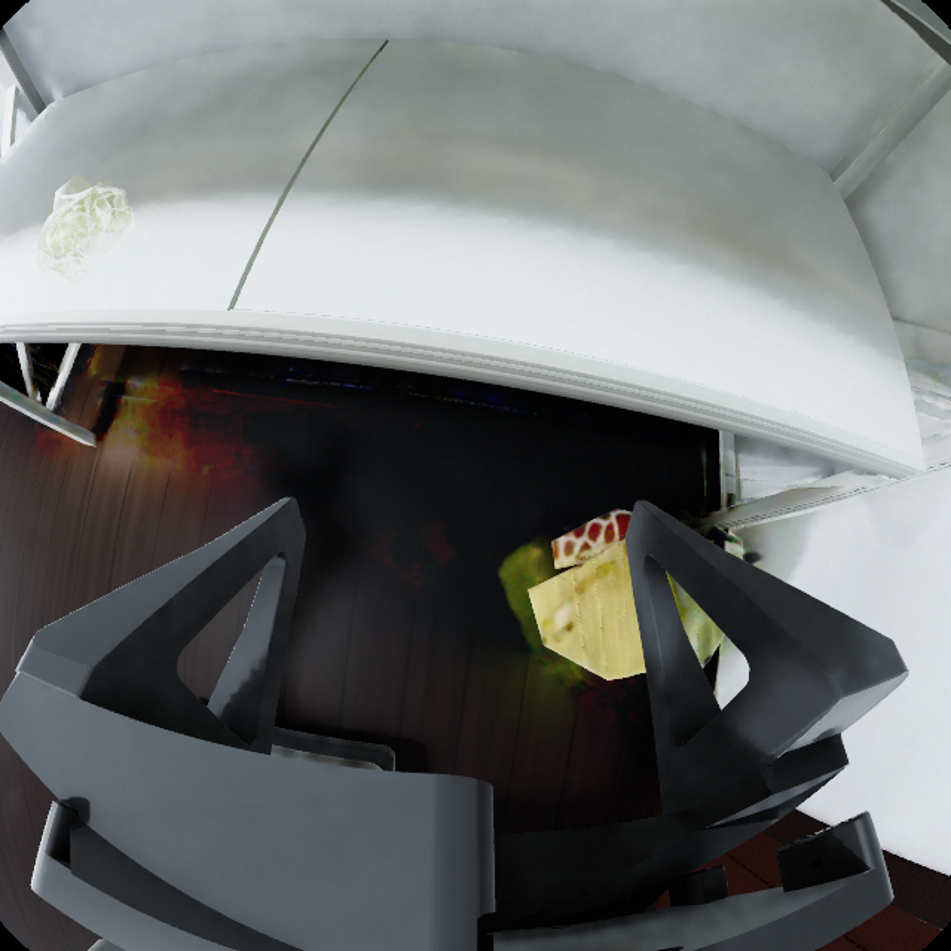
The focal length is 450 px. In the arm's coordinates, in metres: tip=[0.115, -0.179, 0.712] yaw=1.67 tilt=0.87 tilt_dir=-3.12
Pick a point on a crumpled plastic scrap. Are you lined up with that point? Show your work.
Crumpled plastic scrap: pixel (66, 238)
Spot straight below the gripper: (431, 570)
Gap right in the image ≈ -0.329 m
Gap up in the image ≈ 0.225 m
Image right, in the arm's axes = (cos(yaw), sin(yaw)) = (cos(1.67), sin(1.67)) = (-0.099, 0.995)
Image up, in the arm's axes = (-sin(yaw), cos(yaw)) = (-0.995, -0.099)
Move = gap right × image right + gap up × image up = -0.329 × (-0.099, 0.995) + 0.225 × (-0.995, -0.099) = (-0.191, -0.350) m
Goal = tip + move = (0.115, -0.179) + (-0.191, -0.350) = (-0.076, -0.529) m
Length of the move = √((-0.191)² + (-0.350)²) = 0.399 m
Lined up (within 0.02 m)? 0.399 ≥ 0.02, so no
